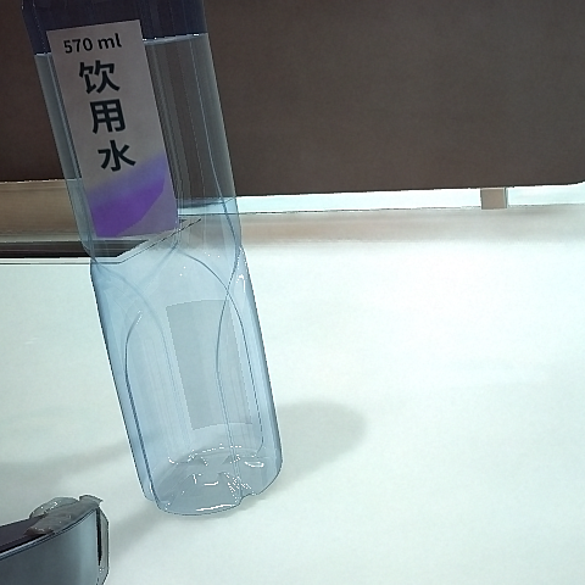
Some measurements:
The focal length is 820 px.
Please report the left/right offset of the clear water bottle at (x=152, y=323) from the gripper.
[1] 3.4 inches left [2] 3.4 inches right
1
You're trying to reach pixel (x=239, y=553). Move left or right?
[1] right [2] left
2
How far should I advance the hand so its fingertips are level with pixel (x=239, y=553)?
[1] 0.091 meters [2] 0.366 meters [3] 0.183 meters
3
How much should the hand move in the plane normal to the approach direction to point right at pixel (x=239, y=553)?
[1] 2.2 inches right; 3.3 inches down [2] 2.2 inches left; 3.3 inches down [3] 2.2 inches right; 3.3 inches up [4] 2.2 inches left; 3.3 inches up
2
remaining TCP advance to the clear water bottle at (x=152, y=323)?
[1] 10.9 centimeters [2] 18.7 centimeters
2
